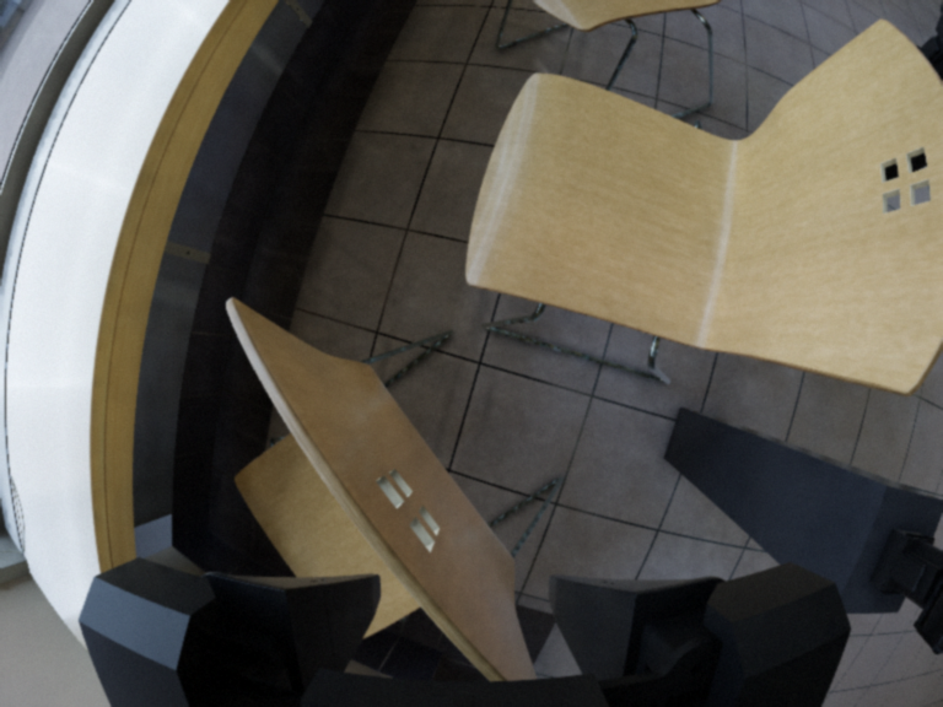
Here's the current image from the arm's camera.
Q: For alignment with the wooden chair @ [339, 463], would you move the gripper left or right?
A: Left
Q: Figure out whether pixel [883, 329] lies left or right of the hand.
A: Right
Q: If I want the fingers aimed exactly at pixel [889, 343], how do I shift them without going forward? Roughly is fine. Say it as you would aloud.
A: Thirty-five centimetres right, then eleven centimetres up
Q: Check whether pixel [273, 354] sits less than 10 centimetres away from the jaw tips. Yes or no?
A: No
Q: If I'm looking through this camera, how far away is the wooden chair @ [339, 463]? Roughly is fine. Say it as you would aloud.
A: Twenty-three centimetres
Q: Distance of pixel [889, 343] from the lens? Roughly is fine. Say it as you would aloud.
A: Twenty-one centimetres
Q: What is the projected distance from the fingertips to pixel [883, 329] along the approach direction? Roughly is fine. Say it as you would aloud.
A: Six centimetres
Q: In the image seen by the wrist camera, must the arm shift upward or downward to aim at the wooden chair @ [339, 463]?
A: Up
